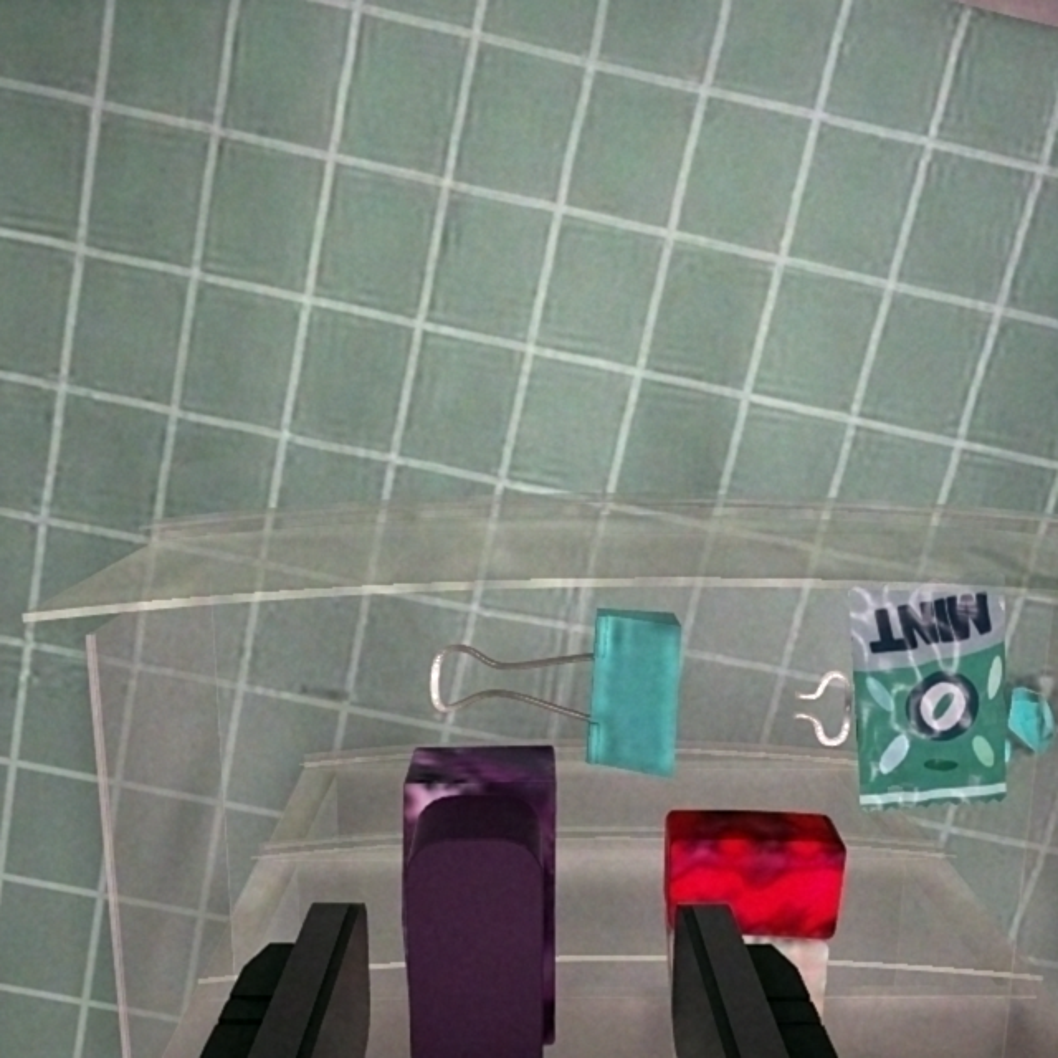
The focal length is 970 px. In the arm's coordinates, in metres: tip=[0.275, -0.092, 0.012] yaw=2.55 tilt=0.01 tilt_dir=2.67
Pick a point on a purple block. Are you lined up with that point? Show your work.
Purple block: at (483, 979)
Spot straight below the gripper: (520, 720)
Offset right in the picture: about -0.007 m
Offset up in the picture: about -0.038 m
Picture right, in the arm's axes = (cos(yaw), sin(yaw)) = (cos(2.55), sin(2.55)) = (-0.830, 0.558)
Picture up, in the arm's axes = (-sin(yaw), cos(yaw)) = (-0.558, -0.830)
Move = offset right * picture right + offset up * picture up = -0.007 * (-0.830, 0.558) + (-0.038) * (-0.558, -0.830) = (0.027, 0.028) m
Target = tip + move = (0.275, -0.092) + (0.027, 0.028) = (0.302, -0.064) m
Length of the move = sqrt(0.027^2 + 0.028^2) = 0.039 m
Lined up (within 0.02 m)? 0.039 >= 0.02, so no
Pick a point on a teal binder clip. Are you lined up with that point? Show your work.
Teal binder clip: at (624, 675)
Spot straight below the gripper: (520, 720)
Offset right in the picture: about 0.023 m
Offset up in the picture: about 0.013 m
Picture right, in the arm's axes = (cos(yaw), sin(yaw)) = (cos(2.55), sin(2.55)) = (-0.830, 0.558)
Picture up, in the arm's axes = (-sin(yaw), cos(yaw)) = (-0.558, -0.830)
Move = offset right * picture right + offset up * picture up = 0.023 * (-0.830, 0.558) + 0.013 * (-0.558, -0.830) = (-0.026, 0.002) m
Target = tip + move = (0.275, -0.092) + (-0.026, 0.002) = (0.249, -0.090) m
Length of the move = sqrt((-0.026)^2 + 0.002^2) = 0.026 m
Lined up (within 0.02 m)? 0.026 >= 0.02, so no
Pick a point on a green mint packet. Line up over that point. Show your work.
Green mint packet: at (931, 719)
Spot straight below the gripper: (520, 720)
Offset right in the picture: about 0.090 m
Offset up in the picture: about 0.003 m
Picture right, in the arm's axes = (cos(yaw), sin(yaw)) = (cos(2.55), sin(2.55)) = (-0.830, 0.558)
Picture up, in the arm's axes = (-sin(yaw), cos(yaw)) = (-0.558, -0.830)
Move = offset right * picture right + offset up * picture up = 0.090 * (-0.830, 0.558) + 0.003 * (-0.558, -0.830) = (-0.076, 0.048) m
Target = tip + move = (0.275, -0.092) + (-0.076, 0.048) = (0.199, -0.044) m
Length of the move = sqrt((-0.076)^2 + 0.048^2) = 0.090 m
Lined up before moving (within 0.02 m)? 0.090 >= 0.02, so no
